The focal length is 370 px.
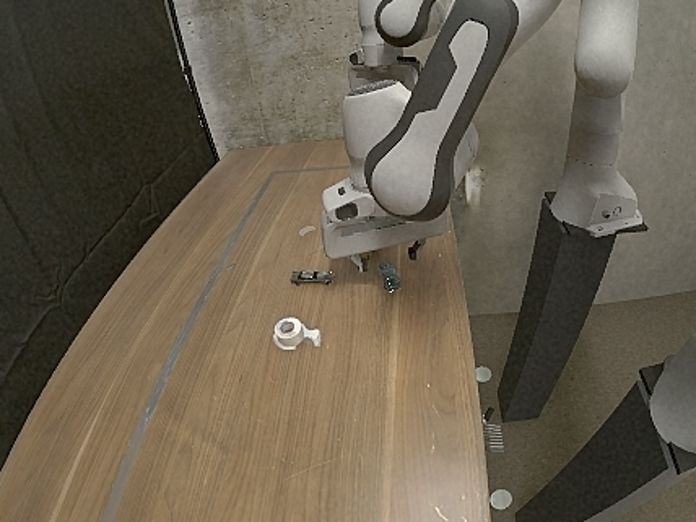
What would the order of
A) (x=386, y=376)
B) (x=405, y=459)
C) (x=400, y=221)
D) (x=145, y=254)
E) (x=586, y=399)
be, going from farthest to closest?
(x=586, y=399)
(x=145, y=254)
(x=400, y=221)
(x=386, y=376)
(x=405, y=459)

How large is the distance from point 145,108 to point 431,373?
0.938 m

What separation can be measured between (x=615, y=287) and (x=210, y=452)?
69.32 inches

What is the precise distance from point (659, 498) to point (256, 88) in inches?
79.16

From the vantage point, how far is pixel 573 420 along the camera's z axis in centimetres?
113.3

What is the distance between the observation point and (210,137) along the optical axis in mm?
1196

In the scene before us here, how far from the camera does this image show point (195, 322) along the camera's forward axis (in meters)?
0.614

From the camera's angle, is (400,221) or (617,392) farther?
(617,392)

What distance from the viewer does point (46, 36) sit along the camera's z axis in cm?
46.7

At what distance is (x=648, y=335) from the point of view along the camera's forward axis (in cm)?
129.9

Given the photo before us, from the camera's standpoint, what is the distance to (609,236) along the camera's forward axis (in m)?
0.651

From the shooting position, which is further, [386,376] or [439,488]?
[386,376]

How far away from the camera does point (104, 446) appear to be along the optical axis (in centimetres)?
42.6

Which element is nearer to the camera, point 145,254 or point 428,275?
point 428,275

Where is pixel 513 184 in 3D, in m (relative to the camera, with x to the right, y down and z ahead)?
(0.585, -0.264, 1.202)

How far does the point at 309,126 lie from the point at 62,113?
2.585 ft

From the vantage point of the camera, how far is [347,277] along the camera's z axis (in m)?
0.659

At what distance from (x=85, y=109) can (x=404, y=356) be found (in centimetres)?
81.1

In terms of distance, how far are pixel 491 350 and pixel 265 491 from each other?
1.305 meters

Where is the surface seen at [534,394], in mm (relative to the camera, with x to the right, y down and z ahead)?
(599, 458, 1065)

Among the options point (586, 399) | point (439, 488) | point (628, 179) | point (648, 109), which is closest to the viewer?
point (439, 488)

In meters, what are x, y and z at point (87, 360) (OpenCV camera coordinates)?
(-0.486, 0.197, 0.559)

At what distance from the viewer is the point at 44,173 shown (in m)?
0.537
